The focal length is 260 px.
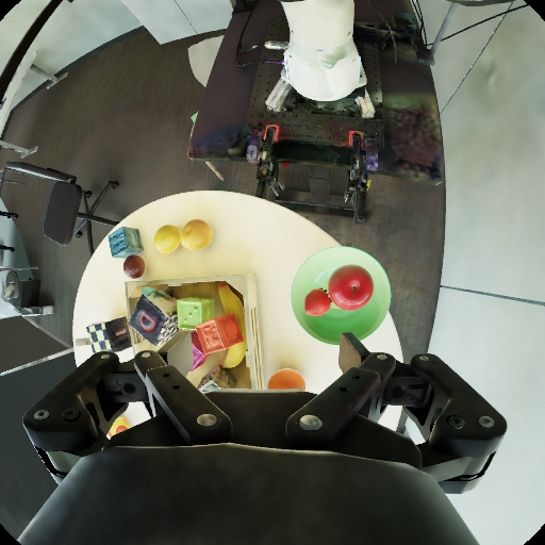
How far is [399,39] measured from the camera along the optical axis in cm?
43.5

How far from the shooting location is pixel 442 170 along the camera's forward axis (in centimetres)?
43.8

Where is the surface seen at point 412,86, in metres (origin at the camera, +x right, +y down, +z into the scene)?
(0.341, -0.452, 0.440)

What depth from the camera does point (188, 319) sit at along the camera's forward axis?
0.455 metres

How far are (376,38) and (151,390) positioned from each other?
819 millimetres

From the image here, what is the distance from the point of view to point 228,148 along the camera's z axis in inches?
20.67

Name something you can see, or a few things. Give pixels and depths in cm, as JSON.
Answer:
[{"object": "swivel chair", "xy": [69, 205], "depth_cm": 135.8}, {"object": "yellow orange fruit", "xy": [193, 232], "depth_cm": 45.1}, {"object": "blue cube", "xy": [120, 244], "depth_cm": 48.9}, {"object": "orange red cube", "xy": [224, 339], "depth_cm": 40.7}, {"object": "plum", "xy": [138, 263], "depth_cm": 49.7}, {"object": "lemon", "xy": [168, 243], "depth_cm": 47.2}]

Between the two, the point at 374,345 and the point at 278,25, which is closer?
the point at 374,345

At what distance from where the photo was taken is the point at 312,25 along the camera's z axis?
0.819 feet

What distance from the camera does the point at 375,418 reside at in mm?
84

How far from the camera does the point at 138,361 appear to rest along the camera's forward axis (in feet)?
0.299

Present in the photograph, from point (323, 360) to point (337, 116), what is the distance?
50.5 centimetres

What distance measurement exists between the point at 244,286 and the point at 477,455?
0.406 metres

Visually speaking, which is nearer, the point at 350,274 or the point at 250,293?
the point at 350,274

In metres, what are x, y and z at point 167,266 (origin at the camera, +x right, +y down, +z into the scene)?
(-0.228, -0.013, 0.524)

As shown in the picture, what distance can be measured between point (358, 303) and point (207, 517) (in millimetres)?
387

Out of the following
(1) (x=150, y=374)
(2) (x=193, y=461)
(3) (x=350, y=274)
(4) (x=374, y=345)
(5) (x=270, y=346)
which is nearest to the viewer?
(2) (x=193, y=461)

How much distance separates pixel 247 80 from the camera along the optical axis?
515mm
